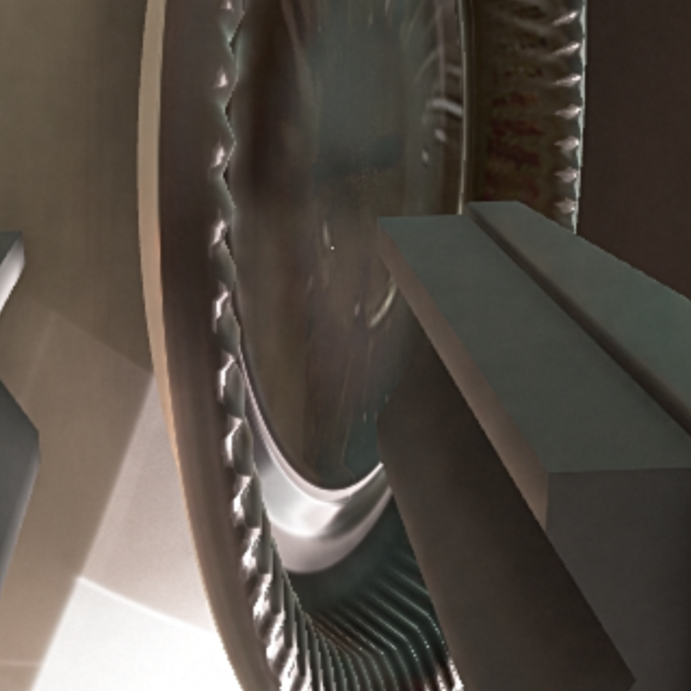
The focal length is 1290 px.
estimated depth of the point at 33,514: 134 mm.
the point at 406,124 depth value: 218 mm.
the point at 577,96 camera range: 268 mm.
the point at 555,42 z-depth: 258 mm.
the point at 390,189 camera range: 214 mm.
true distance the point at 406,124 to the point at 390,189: 13 mm.
